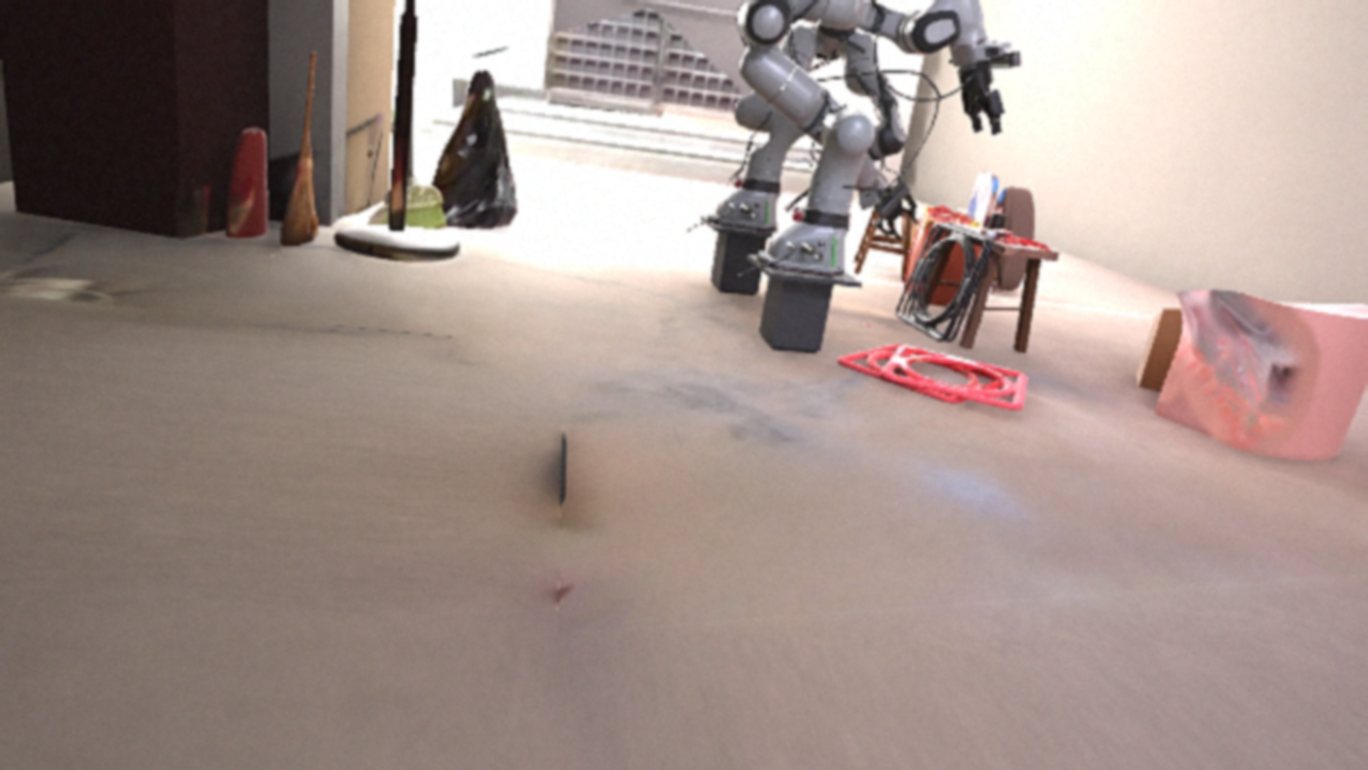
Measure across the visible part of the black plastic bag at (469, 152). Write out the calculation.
Real span ≈ 26.9 cm
Endpoints: (438, 158), (506, 145)
Span in pixels = √((506 − 438)² + (158 − 145)²) = 69 px
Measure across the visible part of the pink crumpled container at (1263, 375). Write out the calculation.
Real span ≈ 34.1 cm
Endpoints: (1255, 453), (1271, 301)
Span in pixels = √((1271 − 1255)² + (453 − 301)²) = 153 px
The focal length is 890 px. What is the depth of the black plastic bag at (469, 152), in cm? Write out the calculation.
Depth = focal length × real span / span in pixels = 890 × 26.9 / 69 = 347.0 cm
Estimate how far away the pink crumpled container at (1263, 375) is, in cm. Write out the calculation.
Depth = focal length × real span / span in pixels = 890 × 34.1 / 153 = 198.4 cm
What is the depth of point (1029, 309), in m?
2.59
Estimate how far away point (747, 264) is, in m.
2.82
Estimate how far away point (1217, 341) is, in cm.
206.3
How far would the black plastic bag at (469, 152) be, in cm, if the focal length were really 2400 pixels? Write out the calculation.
Depth = focal length × real span / span in pixels = 2400 × 26.9 / 69 = 935.7 cm
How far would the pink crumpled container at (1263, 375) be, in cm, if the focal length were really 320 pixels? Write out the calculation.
Depth = focal length × real span / span in pixels = 320 × 34.1 / 153 = 71.3 cm
